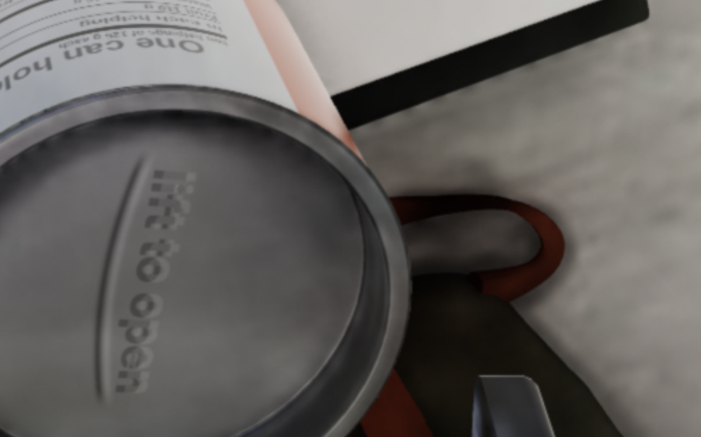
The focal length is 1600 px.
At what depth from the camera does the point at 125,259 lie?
202 millimetres

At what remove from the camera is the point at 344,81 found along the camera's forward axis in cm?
25.1

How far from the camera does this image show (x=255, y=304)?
0.210m

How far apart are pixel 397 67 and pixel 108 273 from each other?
0.229 feet

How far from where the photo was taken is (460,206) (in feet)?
2.640

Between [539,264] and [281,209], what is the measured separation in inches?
24.90

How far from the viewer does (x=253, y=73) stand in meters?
0.192

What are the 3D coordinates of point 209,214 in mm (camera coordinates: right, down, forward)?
(-18, 0, 201)

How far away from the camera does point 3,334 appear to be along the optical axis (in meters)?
0.203

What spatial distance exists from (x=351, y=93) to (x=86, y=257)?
0.529m

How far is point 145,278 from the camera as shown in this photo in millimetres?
204

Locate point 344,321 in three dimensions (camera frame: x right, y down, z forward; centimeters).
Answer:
(-0.1, 1.4, 21.5)

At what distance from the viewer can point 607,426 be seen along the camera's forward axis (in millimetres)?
856

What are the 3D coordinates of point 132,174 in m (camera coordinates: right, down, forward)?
(-0.027, -0.005, 0.196)

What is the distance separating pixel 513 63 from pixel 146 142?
557 mm

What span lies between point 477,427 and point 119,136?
2.16 inches

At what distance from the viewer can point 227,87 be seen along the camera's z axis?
18.4cm
